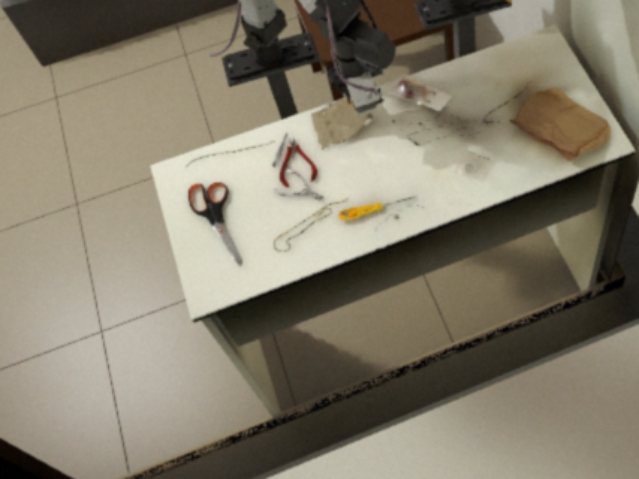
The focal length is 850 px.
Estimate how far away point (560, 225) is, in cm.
234.7
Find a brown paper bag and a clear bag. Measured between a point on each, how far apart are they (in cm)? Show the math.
Brown paper bag: at (554, 110), depth ≈ 177.0 cm
Clear bag: at (478, 168), depth ≈ 173.4 cm
Offset in the image plane ≈ 20.1 cm
Depth offset = 177.0 - 173.4 = 3.6 cm
Distance = sqrt(offset in the image plane^2 + depth offset^2) = sqrt(20.1^2 + 3.6^2) = 20.4 cm
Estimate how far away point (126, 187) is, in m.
2.662
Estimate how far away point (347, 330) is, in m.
2.360
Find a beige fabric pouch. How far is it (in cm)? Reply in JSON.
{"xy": [325, 121], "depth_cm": 183.0}
